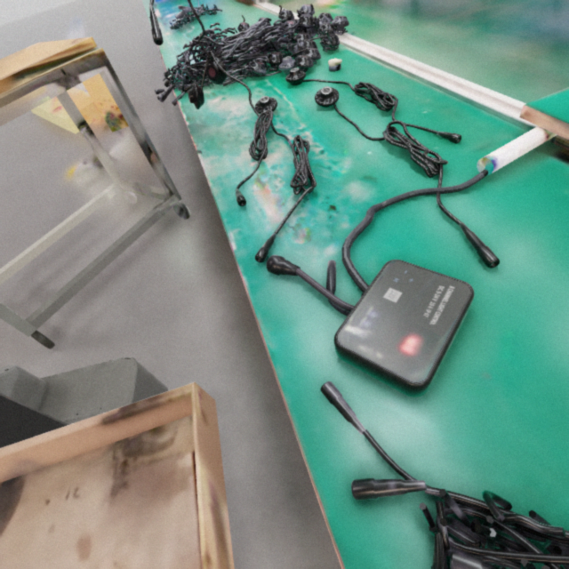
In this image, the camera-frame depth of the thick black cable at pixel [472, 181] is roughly 14.0 in.
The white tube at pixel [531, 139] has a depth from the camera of 14.2 in.
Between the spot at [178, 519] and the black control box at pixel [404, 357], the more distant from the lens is the spot at [178, 519].
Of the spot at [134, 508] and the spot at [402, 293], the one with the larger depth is the spot at [134, 508].
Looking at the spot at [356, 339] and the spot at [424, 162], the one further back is the spot at [424, 162].
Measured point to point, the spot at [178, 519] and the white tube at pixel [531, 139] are 21.3 in apart.
